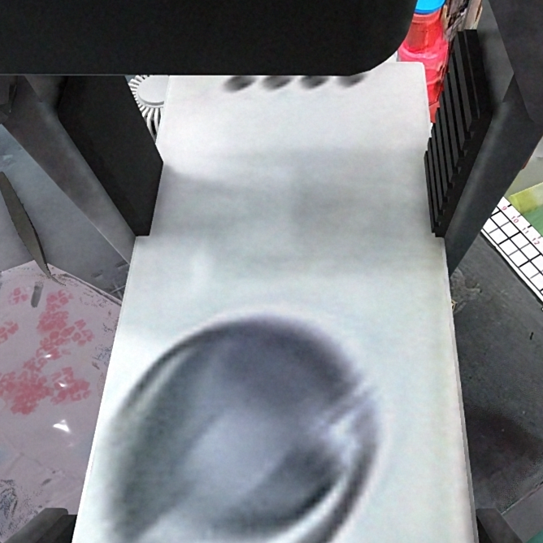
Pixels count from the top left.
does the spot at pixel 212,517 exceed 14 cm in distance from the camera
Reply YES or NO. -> NO
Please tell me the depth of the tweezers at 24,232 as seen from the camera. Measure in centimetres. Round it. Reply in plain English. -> The camera depth at the tweezers at 24,232 is 34 cm.
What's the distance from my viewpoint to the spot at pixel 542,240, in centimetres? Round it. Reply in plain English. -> Seen from the camera, the spot at pixel 542,240 lies at a depth of 31 cm.
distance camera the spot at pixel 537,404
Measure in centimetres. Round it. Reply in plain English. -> The spot at pixel 537,404 has a depth from the camera of 26 cm.
